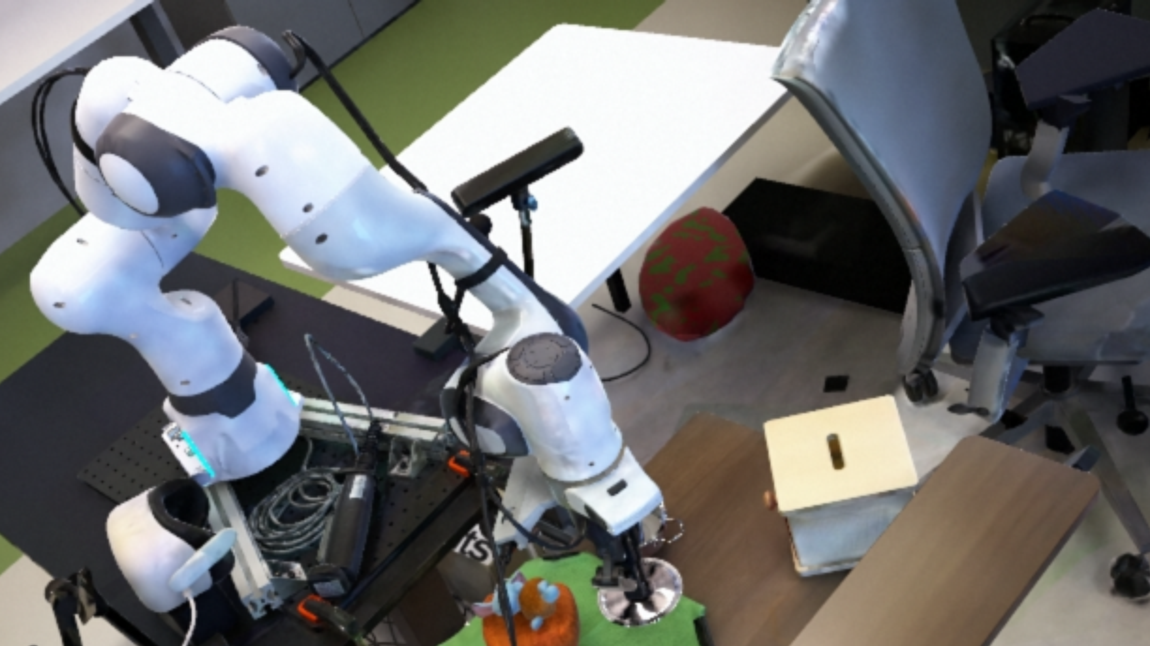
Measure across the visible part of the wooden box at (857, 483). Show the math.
Physical span ≈ 17.8 cm
Endpoints: (765, 504), (916, 471)
Apparent span = √((916 - 765)² + (504 - 471)²) = 155 px
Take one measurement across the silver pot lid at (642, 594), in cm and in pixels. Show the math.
Physical span ≈ 9.4 cm
Endpoints: (611, 619), (676, 569)
Apparent span = √((676 - 611)² + (619 - 569)²) = 82 px
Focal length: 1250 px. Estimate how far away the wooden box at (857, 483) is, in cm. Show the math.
Depth = focal length × physical span / apparent span = 1250 × 17.8 / 155 = 143.5 cm
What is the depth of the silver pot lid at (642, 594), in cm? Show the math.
Depth = focal length × physical span / apparent span = 1250 × 9.4 / 82 = 143.3 cm
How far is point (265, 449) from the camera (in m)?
1.638
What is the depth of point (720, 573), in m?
1.462
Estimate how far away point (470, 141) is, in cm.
235.1
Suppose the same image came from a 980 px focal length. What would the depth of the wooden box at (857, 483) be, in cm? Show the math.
Depth = focal length × physical span / apparent span = 980 × 17.8 / 155 = 112.5 cm
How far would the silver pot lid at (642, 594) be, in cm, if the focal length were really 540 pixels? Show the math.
Depth = focal length × physical span / apparent span = 540 × 9.4 / 82 = 61.9 cm
